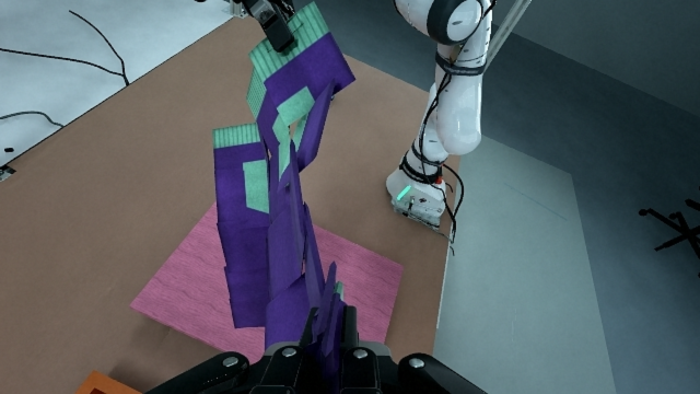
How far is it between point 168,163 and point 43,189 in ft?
0.948

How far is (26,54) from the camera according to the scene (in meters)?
1.037

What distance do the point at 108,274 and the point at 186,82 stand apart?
0.735 meters

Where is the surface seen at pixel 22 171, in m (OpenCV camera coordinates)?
(-0.840, -0.066, 0.833)

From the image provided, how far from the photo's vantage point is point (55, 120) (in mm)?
953

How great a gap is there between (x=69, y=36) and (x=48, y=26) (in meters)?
0.083

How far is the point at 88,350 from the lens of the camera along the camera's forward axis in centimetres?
65.8

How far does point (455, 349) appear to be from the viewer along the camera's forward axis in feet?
5.411

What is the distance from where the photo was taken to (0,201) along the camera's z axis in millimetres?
777

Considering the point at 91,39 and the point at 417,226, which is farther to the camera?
the point at 91,39

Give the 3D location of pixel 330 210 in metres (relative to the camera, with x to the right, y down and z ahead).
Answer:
(-0.060, 0.043, 1.023)

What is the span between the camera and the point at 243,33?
1.462m

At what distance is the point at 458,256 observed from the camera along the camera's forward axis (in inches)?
78.82

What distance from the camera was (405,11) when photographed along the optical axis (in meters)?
0.633

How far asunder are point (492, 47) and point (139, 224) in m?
1.385

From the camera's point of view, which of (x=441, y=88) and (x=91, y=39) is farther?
(x=91, y=39)

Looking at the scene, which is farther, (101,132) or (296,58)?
(101,132)
